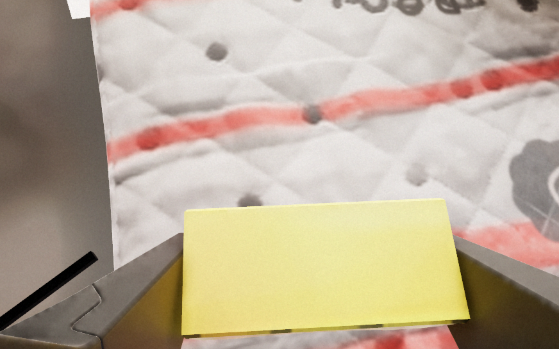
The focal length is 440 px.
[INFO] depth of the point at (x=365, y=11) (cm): 19.6
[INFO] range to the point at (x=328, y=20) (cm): 19.3
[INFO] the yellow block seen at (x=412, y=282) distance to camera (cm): 9.2
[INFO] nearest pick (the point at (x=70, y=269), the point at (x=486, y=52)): point at (x=486, y=52)
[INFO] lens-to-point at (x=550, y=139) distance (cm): 17.6
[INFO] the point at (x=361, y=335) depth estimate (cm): 14.6
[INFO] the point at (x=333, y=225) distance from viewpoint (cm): 9.6
